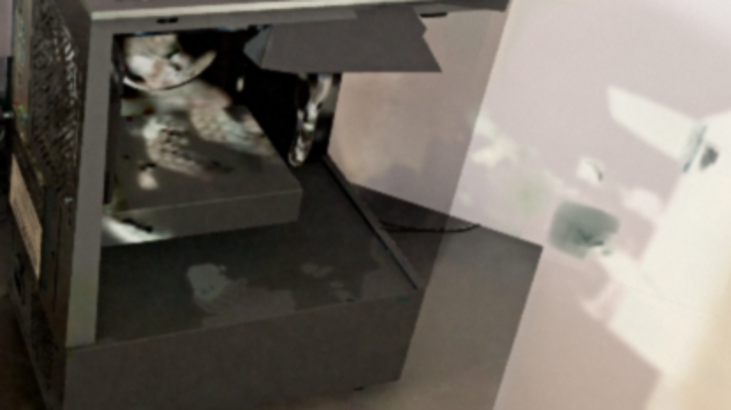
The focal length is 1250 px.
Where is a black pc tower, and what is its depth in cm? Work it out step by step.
Pixel: (201, 285)
Edge pixels: (7, 160), (466, 155)
Size in pixels = √((466 - 7)² + (160 - 155)²) = 459 px
Real size ≈ 35.4 cm
Depth = focal length × real size / size in pixels = 1250 × 35.4 / 459 = 96.4 cm
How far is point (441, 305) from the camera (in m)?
1.18
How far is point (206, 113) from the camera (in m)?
1.03
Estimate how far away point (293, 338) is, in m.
0.98
